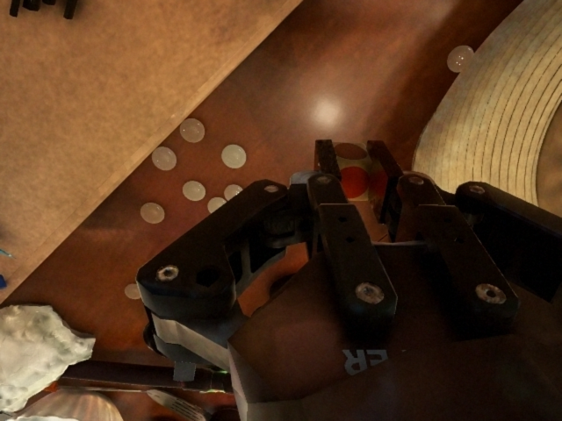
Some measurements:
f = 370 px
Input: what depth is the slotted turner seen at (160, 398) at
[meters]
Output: roughly 0.514 m
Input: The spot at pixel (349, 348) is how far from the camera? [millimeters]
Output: roughly 72 mm
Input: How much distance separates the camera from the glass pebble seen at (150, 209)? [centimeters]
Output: roughly 32.7 cm
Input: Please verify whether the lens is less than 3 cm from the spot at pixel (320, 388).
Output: no
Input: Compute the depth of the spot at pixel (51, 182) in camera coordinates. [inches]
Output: roughly 12.6 in
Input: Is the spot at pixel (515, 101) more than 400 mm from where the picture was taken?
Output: no
